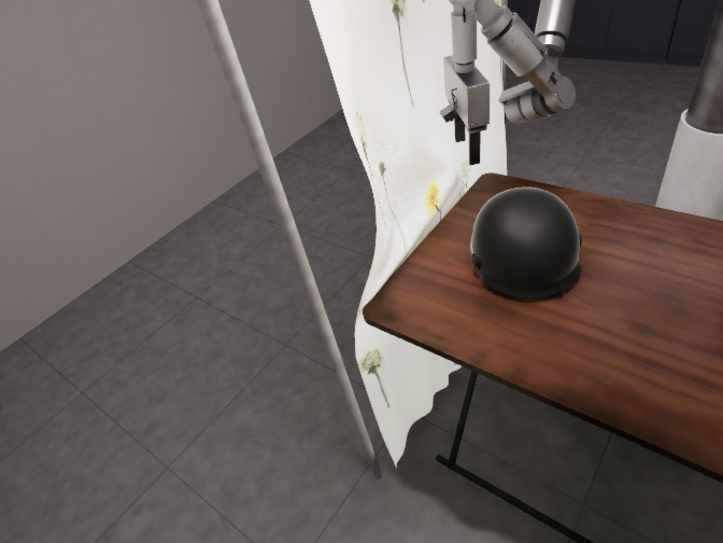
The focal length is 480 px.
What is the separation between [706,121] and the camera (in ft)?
3.354

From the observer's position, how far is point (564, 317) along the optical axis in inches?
35.67

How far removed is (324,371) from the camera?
1846 mm

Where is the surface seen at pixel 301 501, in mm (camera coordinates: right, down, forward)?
(-184, 716, 1494)

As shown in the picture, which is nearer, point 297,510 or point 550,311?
point 550,311

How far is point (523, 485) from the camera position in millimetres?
1398

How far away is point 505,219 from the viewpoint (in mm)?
931

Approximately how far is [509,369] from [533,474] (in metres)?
0.760

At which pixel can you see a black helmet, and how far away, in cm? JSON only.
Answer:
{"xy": [526, 221], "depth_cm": 91.3}

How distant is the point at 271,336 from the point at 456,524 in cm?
103.9

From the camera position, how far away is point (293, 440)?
165.6 cm

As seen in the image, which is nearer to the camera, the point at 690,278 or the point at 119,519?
the point at 690,278

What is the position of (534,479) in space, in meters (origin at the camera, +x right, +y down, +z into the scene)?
(0.517, 0.622, 1.403)

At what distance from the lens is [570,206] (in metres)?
1.145

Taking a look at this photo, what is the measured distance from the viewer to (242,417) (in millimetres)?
1763

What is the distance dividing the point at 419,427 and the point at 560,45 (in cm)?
119.0

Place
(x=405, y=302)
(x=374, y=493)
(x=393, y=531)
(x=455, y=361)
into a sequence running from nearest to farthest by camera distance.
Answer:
(x=455, y=361) < (x=405, y=302) < (x=393, y=531) < (x=374, y=493)

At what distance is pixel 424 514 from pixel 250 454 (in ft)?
2.053
